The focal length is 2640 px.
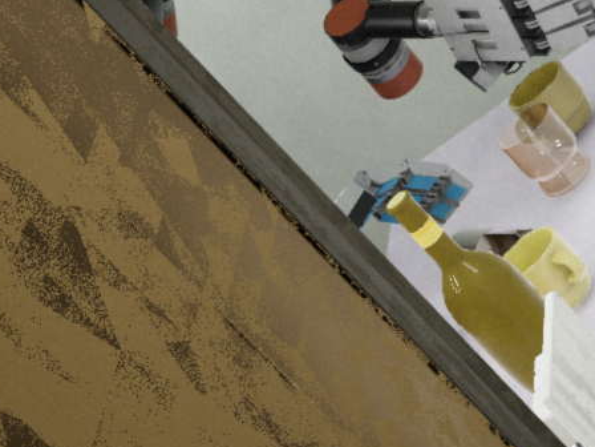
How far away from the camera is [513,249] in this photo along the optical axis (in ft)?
9.609

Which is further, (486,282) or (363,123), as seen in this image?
(363,123)

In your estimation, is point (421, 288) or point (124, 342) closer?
point (124, 342)

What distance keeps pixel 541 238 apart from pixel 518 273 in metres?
0.195

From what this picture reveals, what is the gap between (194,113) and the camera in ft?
5.689

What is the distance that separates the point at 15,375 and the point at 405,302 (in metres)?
0.526

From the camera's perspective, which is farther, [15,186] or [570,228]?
[570,228]

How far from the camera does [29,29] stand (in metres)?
1.628

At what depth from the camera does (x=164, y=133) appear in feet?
5.517

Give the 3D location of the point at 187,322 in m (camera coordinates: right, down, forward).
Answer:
(-0.065, 0.059, 1.565)

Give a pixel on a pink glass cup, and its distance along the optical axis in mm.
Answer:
(547,162), 3092 mm

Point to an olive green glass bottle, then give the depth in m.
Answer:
(508, 298), 2.710 m

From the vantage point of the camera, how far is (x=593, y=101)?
3.283 meters

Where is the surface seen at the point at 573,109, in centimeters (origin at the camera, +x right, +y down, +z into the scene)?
(33.7, -13.9, 322.0)

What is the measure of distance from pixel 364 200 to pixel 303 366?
1.293 m

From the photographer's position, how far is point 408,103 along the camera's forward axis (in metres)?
3.946

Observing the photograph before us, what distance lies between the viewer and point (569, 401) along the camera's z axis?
1.990m

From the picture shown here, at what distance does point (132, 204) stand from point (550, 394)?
1.546ft

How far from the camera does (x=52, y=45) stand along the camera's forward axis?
1640mm
